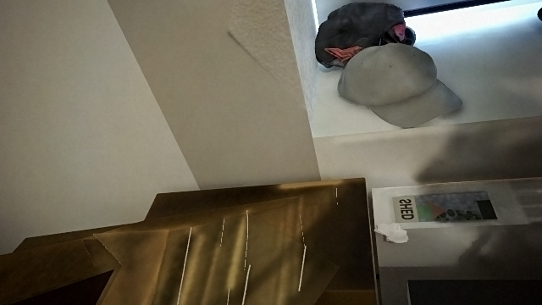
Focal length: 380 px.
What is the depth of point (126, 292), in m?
0.716
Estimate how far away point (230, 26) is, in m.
0.648
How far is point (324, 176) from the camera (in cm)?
84.5
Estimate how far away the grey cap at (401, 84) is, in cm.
77.7
